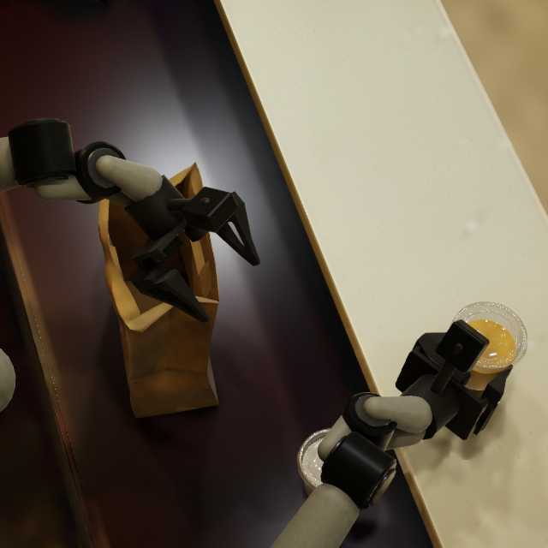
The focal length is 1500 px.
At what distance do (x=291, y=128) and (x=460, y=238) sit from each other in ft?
0.86

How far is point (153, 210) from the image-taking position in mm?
1578

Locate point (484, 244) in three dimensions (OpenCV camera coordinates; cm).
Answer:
(26.1, -3.7, 186.3)

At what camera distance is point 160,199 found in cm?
157.8

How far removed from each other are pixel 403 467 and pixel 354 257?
0.900 ft

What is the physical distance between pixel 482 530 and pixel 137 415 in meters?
0.51

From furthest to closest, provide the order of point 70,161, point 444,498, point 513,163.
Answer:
point 513,163 → point 444,498 → point 70,161

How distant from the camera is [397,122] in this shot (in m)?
1.95

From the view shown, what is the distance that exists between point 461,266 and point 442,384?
0.883ft

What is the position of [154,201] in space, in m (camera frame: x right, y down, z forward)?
(-0.126, -0.076, 1.576)

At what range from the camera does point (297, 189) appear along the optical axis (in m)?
1.88

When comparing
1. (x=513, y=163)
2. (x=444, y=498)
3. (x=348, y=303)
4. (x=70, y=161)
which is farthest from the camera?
(x=513, y=163)

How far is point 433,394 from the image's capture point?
162.0 centimetres

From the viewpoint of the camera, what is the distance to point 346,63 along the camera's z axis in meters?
2.00

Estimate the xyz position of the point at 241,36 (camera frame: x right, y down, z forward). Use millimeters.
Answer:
(-43, -318, 2007)

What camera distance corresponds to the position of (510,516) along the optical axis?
1.68 metres

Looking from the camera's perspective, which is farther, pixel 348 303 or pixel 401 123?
pixel 401 123

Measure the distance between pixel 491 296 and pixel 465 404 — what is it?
22.8 centimetres

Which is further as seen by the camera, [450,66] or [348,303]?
[450,66]

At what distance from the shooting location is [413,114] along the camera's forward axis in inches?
77.22

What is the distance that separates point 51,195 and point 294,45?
0.58m

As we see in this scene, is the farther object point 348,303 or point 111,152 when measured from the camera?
point 348,303

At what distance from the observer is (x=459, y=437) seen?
172.1 cm
